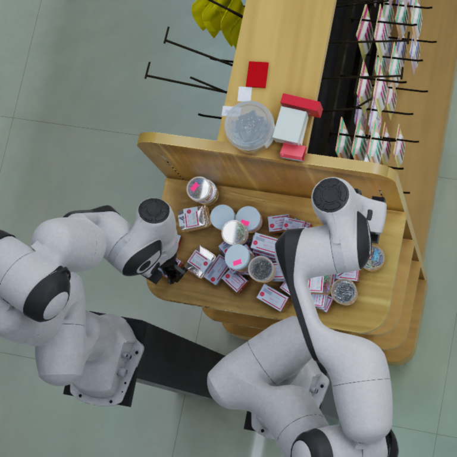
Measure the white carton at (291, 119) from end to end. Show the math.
Physical size ≈ 7.7 cm
Endpoints: (285, 142), (295, 108)
Apparent size = sqrt((295 - 285)^2 + (142 - 108)^2) = 35 px
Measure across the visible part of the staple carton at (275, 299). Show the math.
Physical size ≈ 7.0 cm
Endpoints: (260, 290), (285, 305)
Apparent size = sqrt((285 - 260)^2 + (305 - 290)^2) = 29 px
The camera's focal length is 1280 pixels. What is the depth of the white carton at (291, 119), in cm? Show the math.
Distance = focal length * physical size / apparent size = 1280 * 7.7 / 35 = 281.6 cm
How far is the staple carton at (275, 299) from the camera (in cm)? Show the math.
Distance = focal length * physical size / apparent size = 1280 * 7.0 / 29 = 309.0 cm
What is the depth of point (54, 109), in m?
4.349
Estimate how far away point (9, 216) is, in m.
4.294
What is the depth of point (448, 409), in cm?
385.8
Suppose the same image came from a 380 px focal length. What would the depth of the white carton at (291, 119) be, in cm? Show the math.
Distance = focal length * physical size / apparent size = 380 * 7.7 / 35 = 83.6 cm
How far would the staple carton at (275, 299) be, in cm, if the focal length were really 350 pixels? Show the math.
Distance = focal length * physical size / apparent size = 350 * 7.0 / 29 = 84.5 cm
